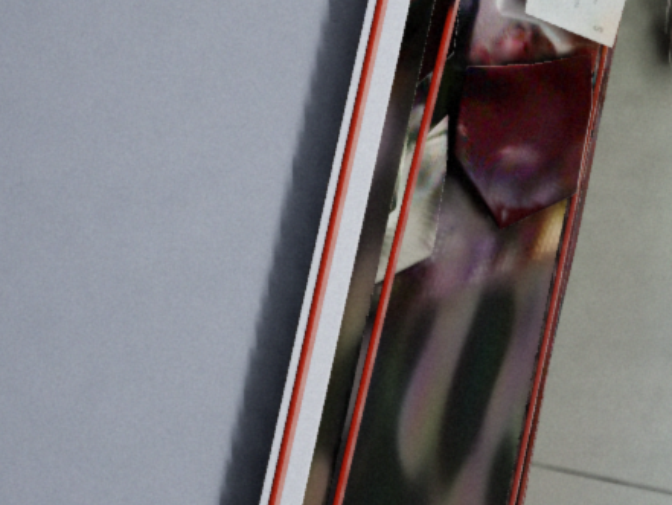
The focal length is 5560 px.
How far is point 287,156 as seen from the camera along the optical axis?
3457 millimetres

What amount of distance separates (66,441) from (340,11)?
1.058 ft

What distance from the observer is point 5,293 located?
11.274 ft

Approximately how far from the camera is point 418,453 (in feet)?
14.633

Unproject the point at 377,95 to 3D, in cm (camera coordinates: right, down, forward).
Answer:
(2.9, -11.0, 391.4)

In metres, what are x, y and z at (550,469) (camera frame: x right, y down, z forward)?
(0.203, 0.204, 5.262)

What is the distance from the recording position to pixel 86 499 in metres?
3.403

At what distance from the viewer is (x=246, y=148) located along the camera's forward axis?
3.458m

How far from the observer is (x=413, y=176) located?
4197 millimetres

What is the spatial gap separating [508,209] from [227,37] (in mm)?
1031

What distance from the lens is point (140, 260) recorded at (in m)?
3.441

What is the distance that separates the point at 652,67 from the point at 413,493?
1.010 metres

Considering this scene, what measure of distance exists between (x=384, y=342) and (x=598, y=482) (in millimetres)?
834

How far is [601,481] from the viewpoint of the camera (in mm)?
5258

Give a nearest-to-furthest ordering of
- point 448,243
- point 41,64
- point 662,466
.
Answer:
point 41,64 < point 448,243 < point 662,466

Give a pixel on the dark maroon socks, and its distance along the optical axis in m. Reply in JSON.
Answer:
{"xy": [518, 116], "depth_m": 4.499}

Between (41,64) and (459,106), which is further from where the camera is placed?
(459,106)
